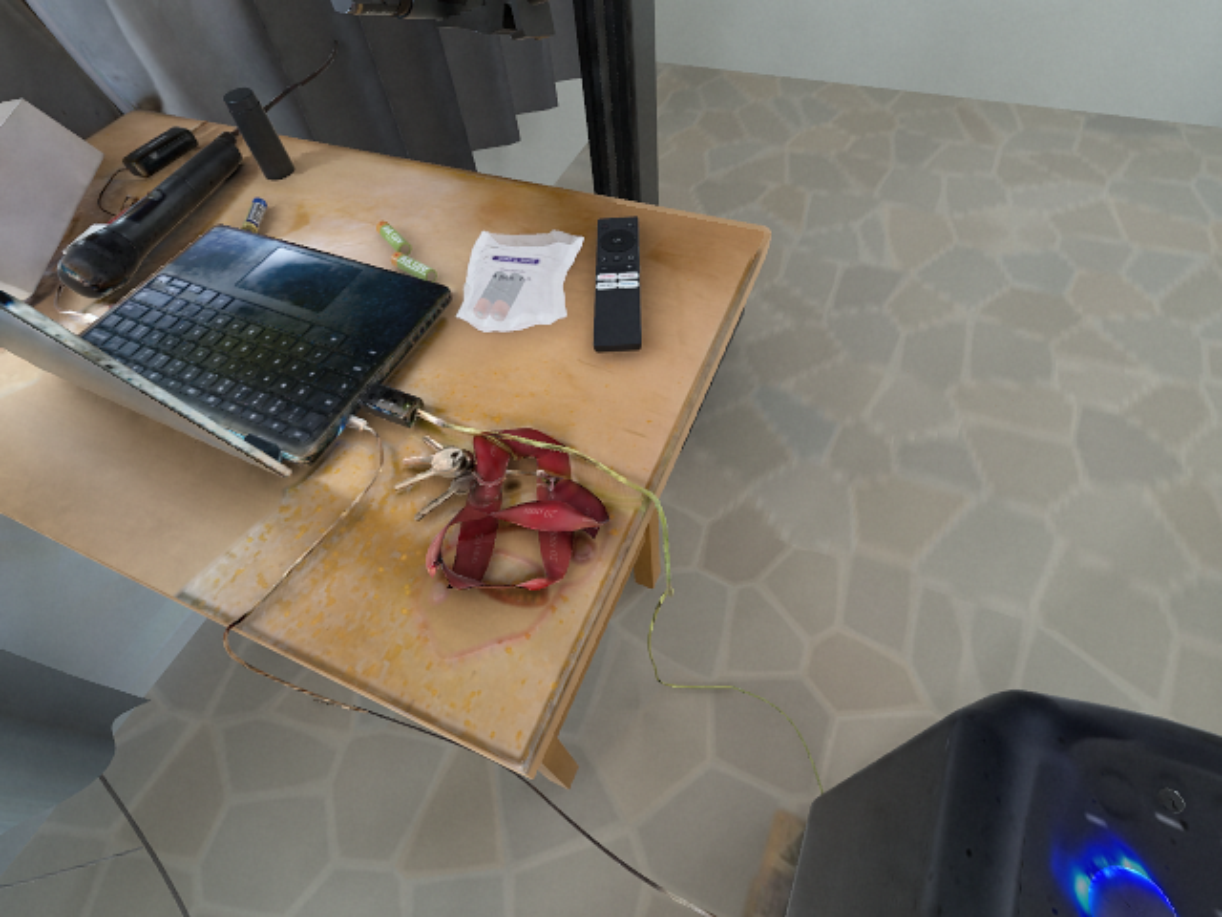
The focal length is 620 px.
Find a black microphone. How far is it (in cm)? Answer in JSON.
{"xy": [109, 272], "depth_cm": 59.4}
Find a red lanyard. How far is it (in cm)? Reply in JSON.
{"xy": [556, 503], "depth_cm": 42.5}
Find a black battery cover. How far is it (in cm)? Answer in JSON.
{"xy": [249, 115], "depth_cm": 66.0}
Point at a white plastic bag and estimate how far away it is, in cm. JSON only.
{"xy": [527, 268], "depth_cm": 56.4}
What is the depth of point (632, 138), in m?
1.126
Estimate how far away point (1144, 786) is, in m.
0.388
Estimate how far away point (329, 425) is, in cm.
48.3
